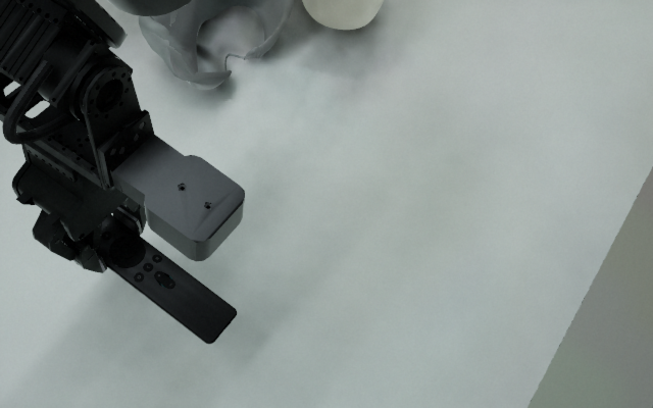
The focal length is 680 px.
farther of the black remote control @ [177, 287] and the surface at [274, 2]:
surface at [274, 2]
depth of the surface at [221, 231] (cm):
41.0
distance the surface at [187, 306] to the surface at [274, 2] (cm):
37.1
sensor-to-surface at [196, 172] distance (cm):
41.7
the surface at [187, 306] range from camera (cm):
55.6
